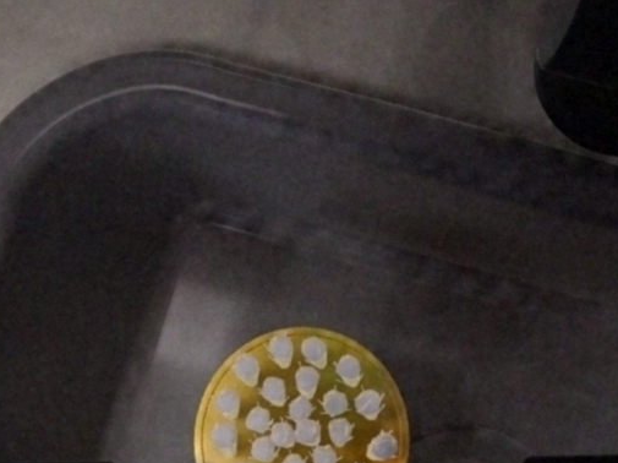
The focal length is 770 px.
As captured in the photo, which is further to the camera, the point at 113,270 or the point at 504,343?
the point at 504,343

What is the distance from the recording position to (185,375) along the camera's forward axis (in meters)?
0.206

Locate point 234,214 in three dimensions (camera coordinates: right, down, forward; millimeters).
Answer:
(-21, -5, 212)

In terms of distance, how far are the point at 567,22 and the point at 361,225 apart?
3.33 inches

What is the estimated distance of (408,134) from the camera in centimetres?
14.8

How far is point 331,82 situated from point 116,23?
45 mm

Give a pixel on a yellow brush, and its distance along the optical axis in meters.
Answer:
(335,393), 0.133 meters

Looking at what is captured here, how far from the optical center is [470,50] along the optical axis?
157mm

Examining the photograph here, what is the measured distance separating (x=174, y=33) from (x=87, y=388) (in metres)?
0.088

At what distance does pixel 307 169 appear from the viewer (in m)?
0.165

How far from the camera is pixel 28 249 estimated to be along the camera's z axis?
153mm

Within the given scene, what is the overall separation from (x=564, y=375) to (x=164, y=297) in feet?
0.362

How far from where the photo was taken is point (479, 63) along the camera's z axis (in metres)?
0.157

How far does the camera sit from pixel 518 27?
0.519 feet

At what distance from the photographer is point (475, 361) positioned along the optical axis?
0.209m

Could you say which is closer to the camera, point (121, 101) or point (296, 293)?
point (121, 101)

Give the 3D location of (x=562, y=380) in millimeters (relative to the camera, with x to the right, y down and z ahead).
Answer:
(68, 40, 208)

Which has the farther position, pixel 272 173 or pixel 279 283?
pixel 279 283
